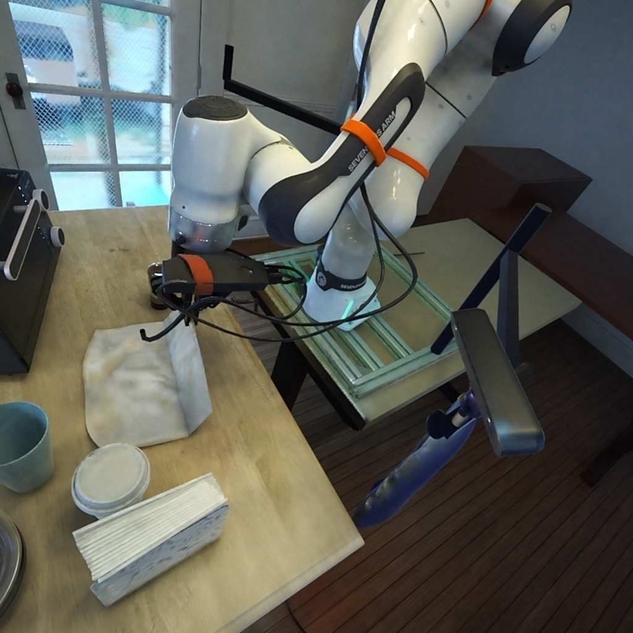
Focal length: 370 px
Find the real distance, not the image one, between the white lidded cup at pixel <110, 472> and the spot at pixel <147, 515>.
a: 6.8 cm b: 10.4 cm c: 4.5 cm d: 16.0 cm
Answer:
b
Please identify which of the white lidded cup at pixel <110, 472> and the white paper napkins at pixel <144, 529> is nearest the camera.
a: the white lidded cup b: the white paper napkins
Answer:
b
Between the spot at pixel <147, 515> and the spot at pixel <536, 589>, which is further from where the shot was taken?
a: the spot at pixel <536, 589> b: the spot at pixel <147, 515>
Answer:
a
How much distance separates the camera from the spot at pixel <117, 392>?
a: 145.1 cm b: 67.5 cm c: 311.8 cm d: 31.4 cm
Answer:
b
